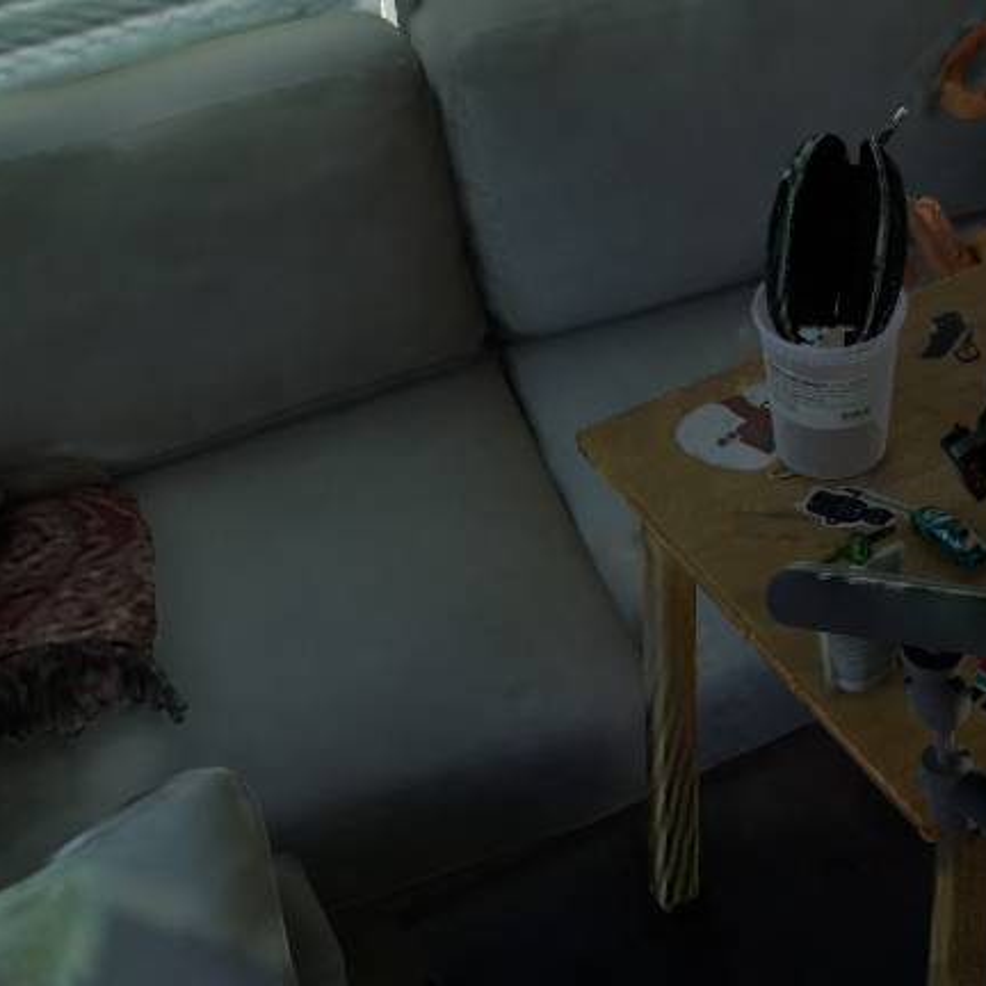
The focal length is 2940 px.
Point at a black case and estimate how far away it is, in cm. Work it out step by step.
Position in the image: (827, 206)
Edges: (836, 135), (836, 328)
Size in pixels = 328 - 135 = 193 px
Actual size ≈ 14.4 cm
Distance from the camera = focal length * actual size / size in pixels = 2940 * 14.4 / 193 = 219.4 cm
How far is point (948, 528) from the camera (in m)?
2.176
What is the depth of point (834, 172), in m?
2.211
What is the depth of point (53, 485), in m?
3.072
